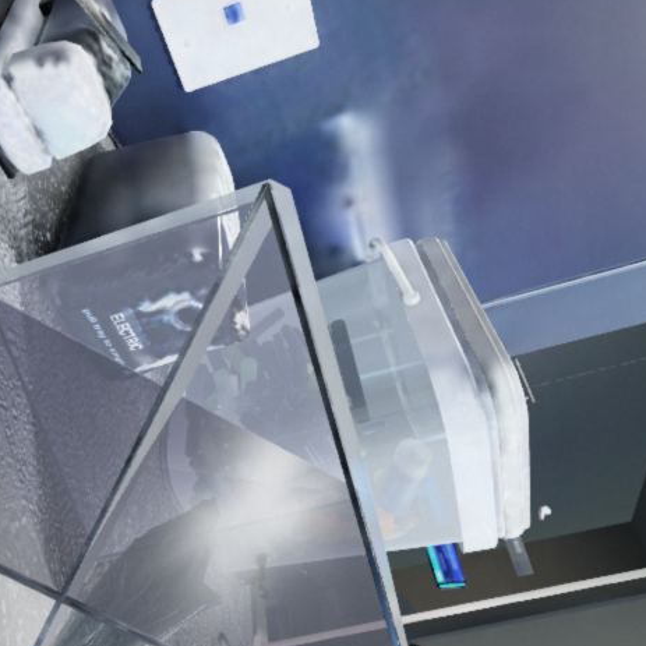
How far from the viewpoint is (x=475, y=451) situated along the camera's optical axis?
1.331ft

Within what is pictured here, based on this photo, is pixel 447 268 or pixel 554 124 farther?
pixel 554 124

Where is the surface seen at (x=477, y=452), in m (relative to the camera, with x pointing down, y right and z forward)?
(0.087, 0.101, 0.407)

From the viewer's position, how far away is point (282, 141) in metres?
0.573

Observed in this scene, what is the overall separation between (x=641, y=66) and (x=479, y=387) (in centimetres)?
36.2

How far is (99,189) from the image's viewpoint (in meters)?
0.399

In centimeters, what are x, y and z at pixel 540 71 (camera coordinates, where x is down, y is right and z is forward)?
(-21.2, 18.4, 57.4)

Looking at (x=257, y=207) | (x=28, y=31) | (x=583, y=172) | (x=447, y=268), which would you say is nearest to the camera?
(x=257, y=207)

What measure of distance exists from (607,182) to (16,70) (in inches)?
22.24

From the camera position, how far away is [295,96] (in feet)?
1.799

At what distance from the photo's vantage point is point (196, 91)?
530 millimetres

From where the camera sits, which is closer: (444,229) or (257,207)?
(257,207)

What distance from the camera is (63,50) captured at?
0.307 m

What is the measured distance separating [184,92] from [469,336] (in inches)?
12.28

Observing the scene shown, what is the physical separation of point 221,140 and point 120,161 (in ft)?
0.497

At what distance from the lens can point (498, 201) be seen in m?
0.657

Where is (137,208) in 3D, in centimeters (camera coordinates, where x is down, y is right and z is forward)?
(-6.9, -11.4, 37.2)

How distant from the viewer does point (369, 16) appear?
0.517m

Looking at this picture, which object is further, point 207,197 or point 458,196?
point 458,196

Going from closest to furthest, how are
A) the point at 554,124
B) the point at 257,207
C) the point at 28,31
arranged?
1. the point at 257,207
2. the point at 28,31
3. the point at 554,124

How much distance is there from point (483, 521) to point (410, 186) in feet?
1.084

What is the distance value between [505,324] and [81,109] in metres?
0.594

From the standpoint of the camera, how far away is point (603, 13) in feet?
1.805
